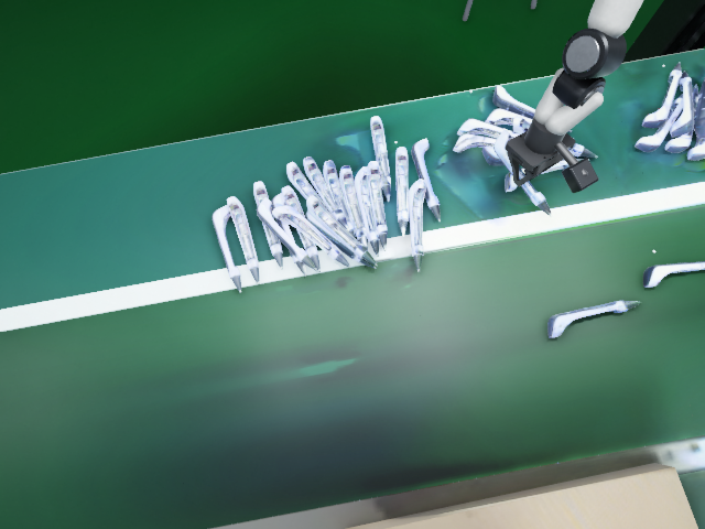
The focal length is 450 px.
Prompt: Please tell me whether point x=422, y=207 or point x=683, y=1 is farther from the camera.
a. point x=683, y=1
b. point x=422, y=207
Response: a.

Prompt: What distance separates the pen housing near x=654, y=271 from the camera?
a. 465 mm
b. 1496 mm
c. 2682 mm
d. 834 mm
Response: d.

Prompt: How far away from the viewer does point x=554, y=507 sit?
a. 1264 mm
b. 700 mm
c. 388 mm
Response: b.

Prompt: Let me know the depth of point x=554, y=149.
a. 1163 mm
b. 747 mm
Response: b.

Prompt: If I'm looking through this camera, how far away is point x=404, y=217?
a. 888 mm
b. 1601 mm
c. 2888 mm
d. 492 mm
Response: a.

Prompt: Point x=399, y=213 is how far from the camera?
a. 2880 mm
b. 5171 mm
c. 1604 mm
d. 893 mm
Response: d.

